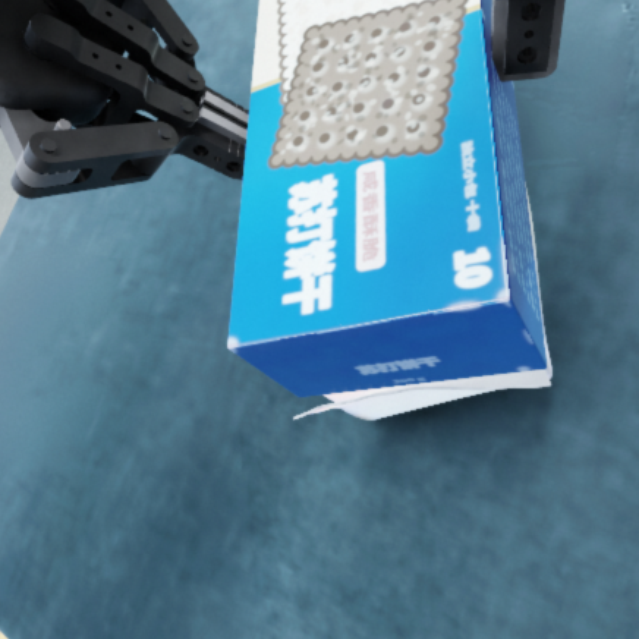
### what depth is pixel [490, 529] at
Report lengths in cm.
around 33.6 cm

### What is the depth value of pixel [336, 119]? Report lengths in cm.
around 25.3 cm

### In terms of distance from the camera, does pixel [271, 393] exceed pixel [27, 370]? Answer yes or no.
no

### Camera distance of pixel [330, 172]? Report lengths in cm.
around 24.3 cm

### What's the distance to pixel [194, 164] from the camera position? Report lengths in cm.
around 53.7 cm

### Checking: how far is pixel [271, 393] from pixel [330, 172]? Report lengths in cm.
around 21.1 cm

